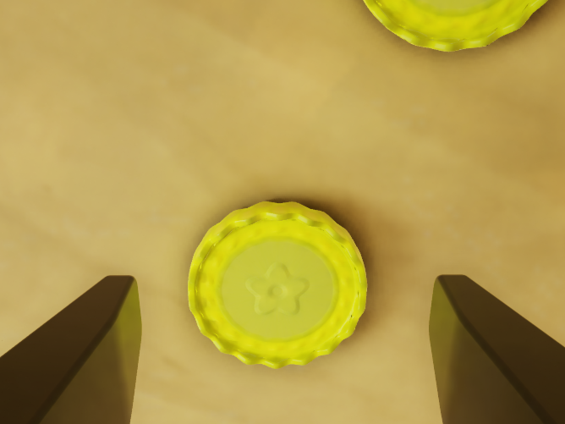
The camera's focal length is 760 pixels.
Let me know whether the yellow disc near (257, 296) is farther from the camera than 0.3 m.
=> nope
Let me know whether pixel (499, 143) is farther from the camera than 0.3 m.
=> nope
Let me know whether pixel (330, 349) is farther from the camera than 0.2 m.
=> nope
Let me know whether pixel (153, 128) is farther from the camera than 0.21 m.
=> nope
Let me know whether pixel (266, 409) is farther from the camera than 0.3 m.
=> nope
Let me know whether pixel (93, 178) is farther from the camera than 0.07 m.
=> yep
